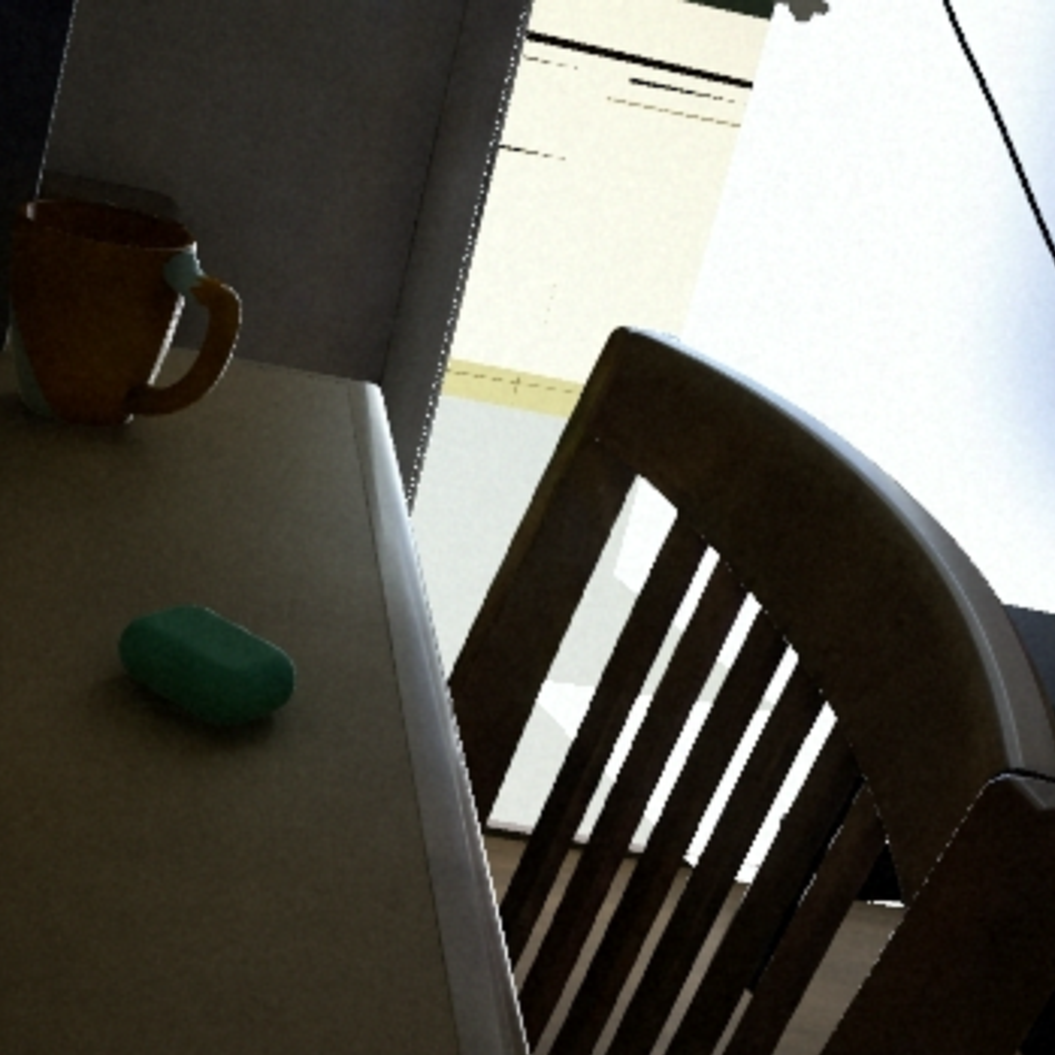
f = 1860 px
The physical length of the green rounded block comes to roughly 6.0 centimetres.
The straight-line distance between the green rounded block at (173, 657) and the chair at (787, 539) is 25.0 centimetres.
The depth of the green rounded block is 63.3 centimetres.
